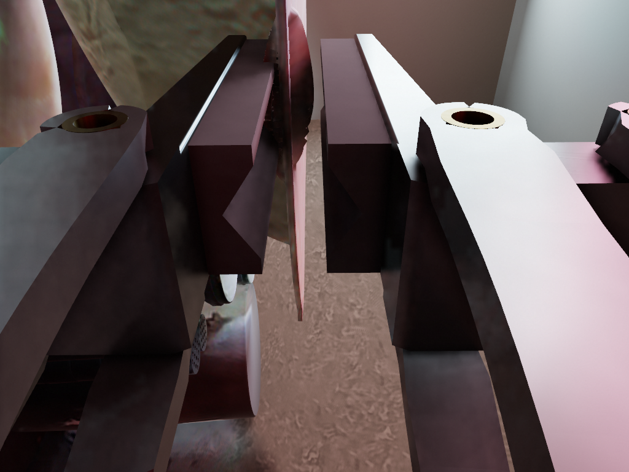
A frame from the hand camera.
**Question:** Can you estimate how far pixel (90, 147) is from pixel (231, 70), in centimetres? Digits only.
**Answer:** 5.0

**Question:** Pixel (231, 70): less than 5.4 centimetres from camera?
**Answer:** no

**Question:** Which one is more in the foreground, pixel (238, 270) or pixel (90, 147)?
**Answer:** pixel (90, 147)

